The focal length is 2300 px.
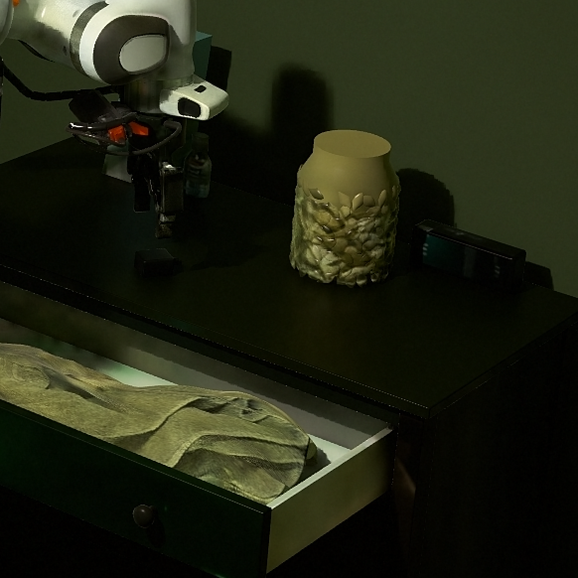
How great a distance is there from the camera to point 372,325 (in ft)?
9.55

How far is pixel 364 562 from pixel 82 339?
0.52 meters

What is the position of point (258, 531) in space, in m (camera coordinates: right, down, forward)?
(-0.034, 0.271, 2.559)

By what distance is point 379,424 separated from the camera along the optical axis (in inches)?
112.17

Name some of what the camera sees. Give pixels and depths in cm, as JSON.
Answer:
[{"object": "black charger", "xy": [160, 256], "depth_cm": 299.5}, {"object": "black rectangular box", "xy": [427, 249], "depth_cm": 308.2}, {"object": "small bottle", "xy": [200, 148], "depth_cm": 324.3}]

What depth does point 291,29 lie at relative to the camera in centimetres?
321.5

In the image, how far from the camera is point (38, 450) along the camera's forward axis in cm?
271.9

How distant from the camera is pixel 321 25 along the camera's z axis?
318.5 cm

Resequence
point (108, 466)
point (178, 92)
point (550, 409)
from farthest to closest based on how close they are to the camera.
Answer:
point (550, 409)
point (178, 92)
point (108, 466)

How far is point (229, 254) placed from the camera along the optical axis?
3086 millimetres

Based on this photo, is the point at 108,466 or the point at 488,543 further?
the point at 488,543

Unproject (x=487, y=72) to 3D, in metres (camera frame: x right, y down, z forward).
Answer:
(0.264, -0.289, 3.056)

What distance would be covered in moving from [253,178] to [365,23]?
1.042ft

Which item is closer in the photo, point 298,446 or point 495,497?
point 298,446

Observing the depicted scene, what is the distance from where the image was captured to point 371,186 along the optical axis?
296.8 cm

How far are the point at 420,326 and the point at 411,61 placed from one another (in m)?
0.41

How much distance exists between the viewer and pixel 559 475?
3181 millimetres

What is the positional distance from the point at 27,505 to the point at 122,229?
401 millimetres
